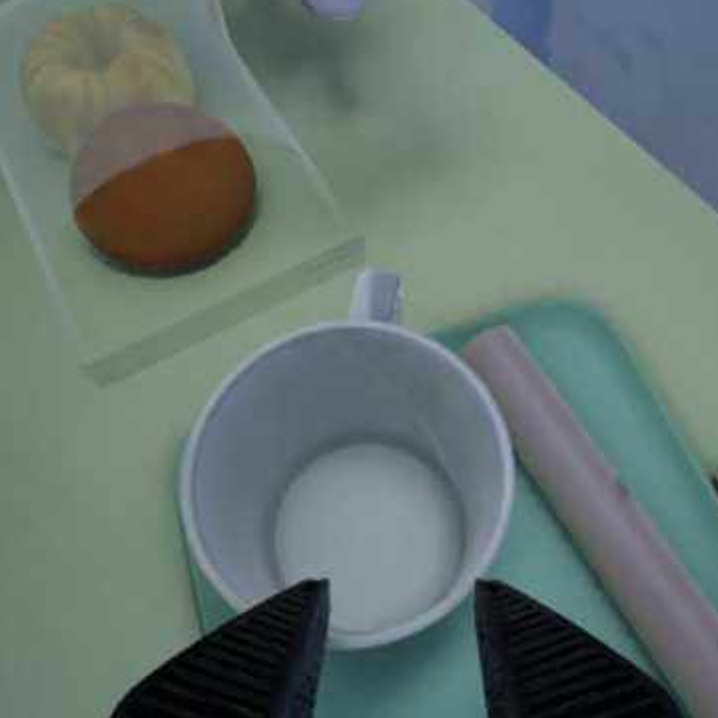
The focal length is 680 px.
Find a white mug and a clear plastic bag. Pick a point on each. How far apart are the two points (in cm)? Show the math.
White mug: pixel (342, 457), depth ~ 30.6 cm
Clear plastic bag: pixel (46, 110), depth ~ 32.0 cm
Gap in the image plane ~ 21.5 cm
Depth gap = 32.0 - 30.6 = 1.4 cm
Total distance = sqrt(gap in the image plane**2 + depth gap**2) = sqrt(21.5**2 + 1.4**2) = 21.5 cm
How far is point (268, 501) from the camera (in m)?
0.28
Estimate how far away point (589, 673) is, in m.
0.12
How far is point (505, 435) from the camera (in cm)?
20.5
